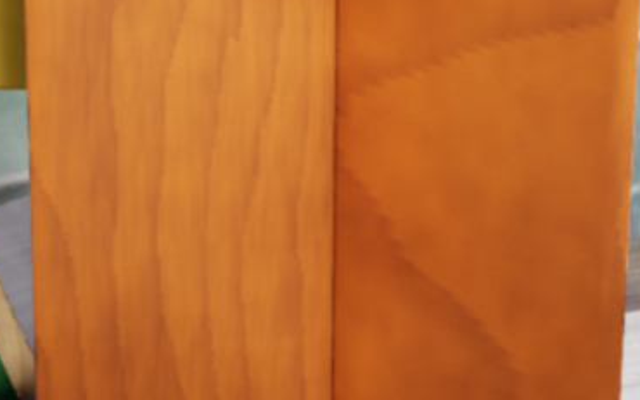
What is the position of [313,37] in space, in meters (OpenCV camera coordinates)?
(-0.001, -0.016, 0.103)

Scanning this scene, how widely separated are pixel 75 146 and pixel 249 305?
0.078 feet

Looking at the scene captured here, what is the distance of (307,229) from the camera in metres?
0.11

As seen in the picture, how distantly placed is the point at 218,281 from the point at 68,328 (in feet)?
0.05

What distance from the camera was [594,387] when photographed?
95 mm

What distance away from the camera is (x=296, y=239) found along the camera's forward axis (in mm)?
106

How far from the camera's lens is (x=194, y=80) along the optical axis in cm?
9.9

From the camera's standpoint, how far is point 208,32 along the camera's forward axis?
0.10 metres

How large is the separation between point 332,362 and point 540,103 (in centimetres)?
3.6

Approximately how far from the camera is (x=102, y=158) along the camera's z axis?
96 mm

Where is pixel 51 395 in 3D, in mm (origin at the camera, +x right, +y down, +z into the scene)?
(-25, 18, 98)

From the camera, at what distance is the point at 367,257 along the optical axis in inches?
4.17

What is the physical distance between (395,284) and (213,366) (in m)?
0.02

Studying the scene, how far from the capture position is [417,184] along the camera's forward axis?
0.334ft

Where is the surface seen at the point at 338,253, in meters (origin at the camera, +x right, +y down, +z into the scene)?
(0.002, 0.005, 0.108)

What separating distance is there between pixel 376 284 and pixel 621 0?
0.121 ft

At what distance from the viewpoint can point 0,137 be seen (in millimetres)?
276
